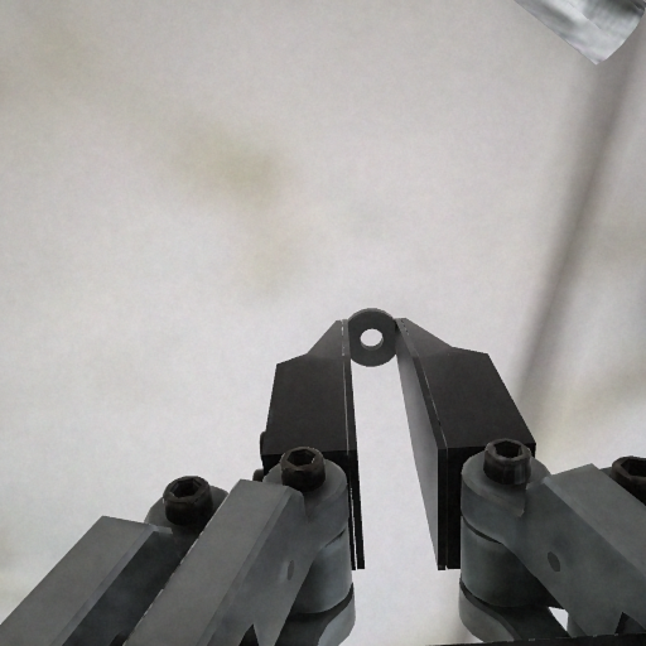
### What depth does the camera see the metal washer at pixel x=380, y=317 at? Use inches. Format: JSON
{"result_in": 5.3}

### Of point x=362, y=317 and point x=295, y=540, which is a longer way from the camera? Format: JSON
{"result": "point x=362, y=317"}

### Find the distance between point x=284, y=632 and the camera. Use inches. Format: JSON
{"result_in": 2.9}

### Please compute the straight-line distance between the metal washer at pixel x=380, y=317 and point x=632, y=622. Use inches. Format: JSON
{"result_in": 3.4}

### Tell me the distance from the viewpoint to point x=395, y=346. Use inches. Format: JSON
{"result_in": 5.3}

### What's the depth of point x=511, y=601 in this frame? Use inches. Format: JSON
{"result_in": 2.9}

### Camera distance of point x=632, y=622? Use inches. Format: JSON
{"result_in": 2.1}

